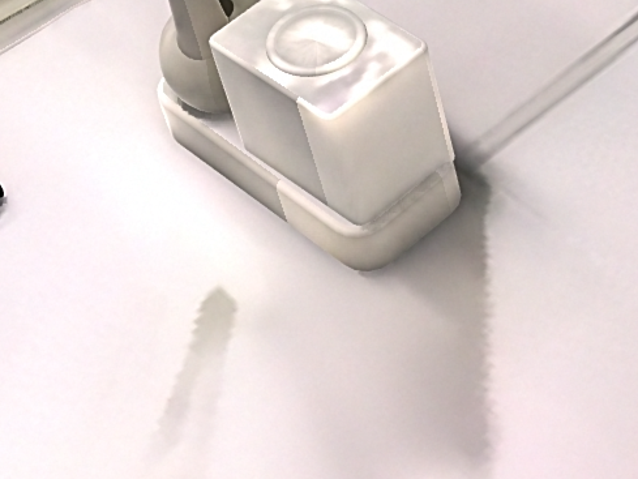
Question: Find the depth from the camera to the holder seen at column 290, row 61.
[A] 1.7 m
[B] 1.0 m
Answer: [A] 1.7 m

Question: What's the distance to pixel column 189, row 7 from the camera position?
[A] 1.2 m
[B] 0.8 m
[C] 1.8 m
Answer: [C] 1.8 m

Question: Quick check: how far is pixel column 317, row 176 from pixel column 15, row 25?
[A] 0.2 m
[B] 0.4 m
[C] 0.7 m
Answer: [B] 0.4 m

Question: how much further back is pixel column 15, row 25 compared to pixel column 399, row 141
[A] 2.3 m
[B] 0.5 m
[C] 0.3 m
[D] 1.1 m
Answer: [C] 0.3 m

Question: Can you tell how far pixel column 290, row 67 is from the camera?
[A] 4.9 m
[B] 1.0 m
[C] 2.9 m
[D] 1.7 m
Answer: [D] 1.7 m

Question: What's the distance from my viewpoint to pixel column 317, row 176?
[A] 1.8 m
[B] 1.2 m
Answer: [A] 1.8 m

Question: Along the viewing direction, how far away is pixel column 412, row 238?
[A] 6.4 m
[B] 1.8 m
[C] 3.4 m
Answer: [B] 1.8 m

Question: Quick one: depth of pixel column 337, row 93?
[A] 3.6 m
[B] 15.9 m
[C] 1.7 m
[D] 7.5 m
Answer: [C] 1.7 m

